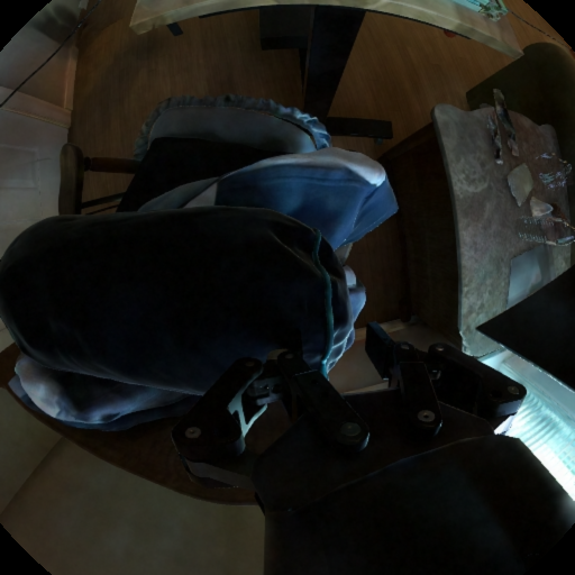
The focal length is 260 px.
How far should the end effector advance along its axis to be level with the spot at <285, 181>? Still 13.2 centimetres.
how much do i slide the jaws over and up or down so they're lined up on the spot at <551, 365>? Correction is 35.1 centimetres right and 8.8 centimetres down.
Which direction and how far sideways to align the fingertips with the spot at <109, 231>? Something like 17.1 centimetres left.
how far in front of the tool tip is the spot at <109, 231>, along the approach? 1.8 centimetres or so.
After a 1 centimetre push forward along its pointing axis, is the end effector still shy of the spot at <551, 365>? yep
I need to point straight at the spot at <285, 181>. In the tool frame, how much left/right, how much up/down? Shift 3.1 centimetres left and 12.2 centimetres up.
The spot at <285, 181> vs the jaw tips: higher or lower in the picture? In the picture, the spot at <285, 181> appears higher than the jaw tips.
